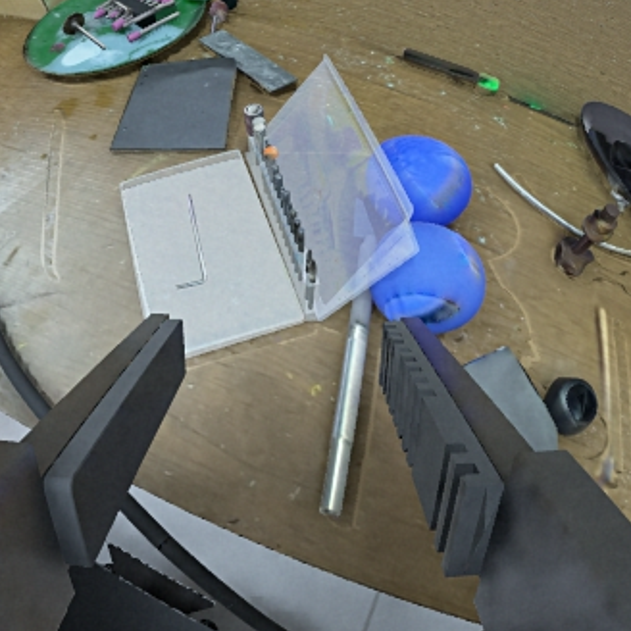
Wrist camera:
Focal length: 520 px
Input: How far into the scene is the bit case located at 326,160, counting from the camera? No need to be exact.
Output: Maybe 21cm.
Input: Work out which of the surface at 50,243 and the surface at 612,154 is closer to the camera.
Output: The surface at 50,243, by the look of it.
Input: how far away is the dark grey square sheet located at 174,91 from the surface at 50,243
No need to be exact.
Output: About 11cm apart.
Input: How much distance separates the camera from the dark grey square sheet located at 174,91? No need to be exact.
Output: It's about 26cm away.
Input: The surface at 91,14 — depth? No need to be exact.
Output: It's about 31cm away.
